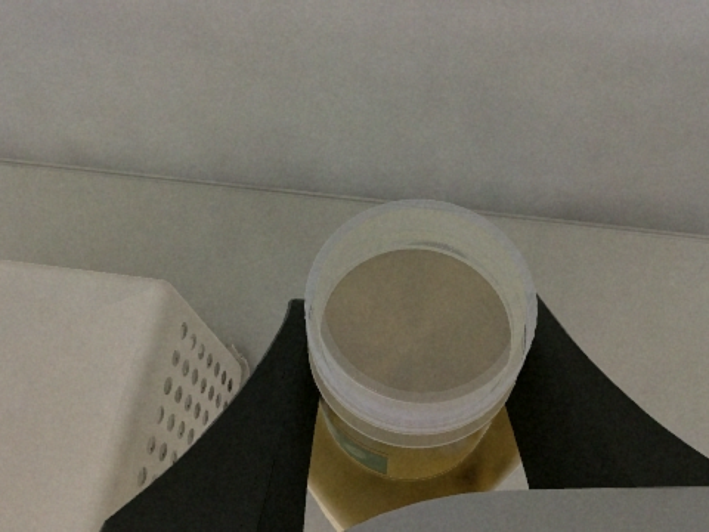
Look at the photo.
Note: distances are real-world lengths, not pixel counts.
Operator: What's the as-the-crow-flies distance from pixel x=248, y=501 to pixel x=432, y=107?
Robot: 0.354 m
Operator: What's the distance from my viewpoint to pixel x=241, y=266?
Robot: 0.490 m
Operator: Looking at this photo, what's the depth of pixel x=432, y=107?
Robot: 0.409 m
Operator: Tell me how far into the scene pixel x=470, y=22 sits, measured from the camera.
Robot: 0.346 m
